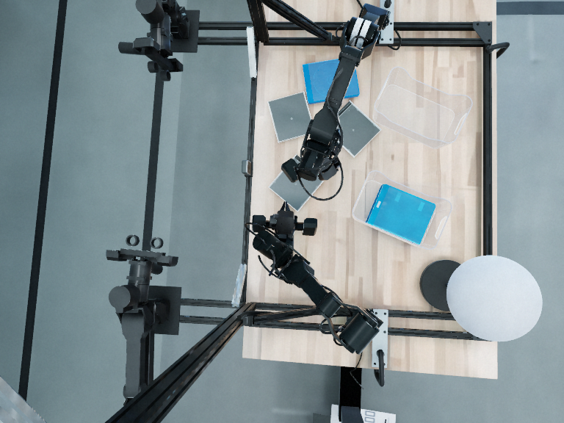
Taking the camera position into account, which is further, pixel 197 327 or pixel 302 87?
pixel 197 327

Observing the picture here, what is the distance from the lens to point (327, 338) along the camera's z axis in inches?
47.59

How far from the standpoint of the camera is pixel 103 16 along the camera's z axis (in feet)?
7.148

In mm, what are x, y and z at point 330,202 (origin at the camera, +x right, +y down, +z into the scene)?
(157, -30, 1247)

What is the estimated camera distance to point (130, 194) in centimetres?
207.3

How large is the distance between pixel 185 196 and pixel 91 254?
23.18 inches

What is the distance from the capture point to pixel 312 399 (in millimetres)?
1914

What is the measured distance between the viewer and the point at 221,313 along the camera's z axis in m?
1.983

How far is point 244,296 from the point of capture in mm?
1235

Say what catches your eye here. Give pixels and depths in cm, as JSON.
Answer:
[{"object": "white globe lamp", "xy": [508, 288], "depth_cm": 80.5}, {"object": "dark jewel case", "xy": [293, 120], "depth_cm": 126.9}, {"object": "blue jewel case", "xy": [416, 216], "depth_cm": 118.7}, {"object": "clear plastic bin", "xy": [362, 202], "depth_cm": 123.7}]

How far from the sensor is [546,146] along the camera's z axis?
1949mm

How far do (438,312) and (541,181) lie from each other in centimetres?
120.0

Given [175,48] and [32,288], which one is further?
[32,288]

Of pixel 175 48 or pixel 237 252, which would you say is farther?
pixel 237 252

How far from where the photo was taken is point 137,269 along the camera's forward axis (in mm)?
1049

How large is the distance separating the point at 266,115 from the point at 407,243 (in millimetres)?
618

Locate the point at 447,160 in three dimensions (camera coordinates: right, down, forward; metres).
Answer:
(0.528, -0.163, 1.234)

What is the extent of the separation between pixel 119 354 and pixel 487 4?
2.198m
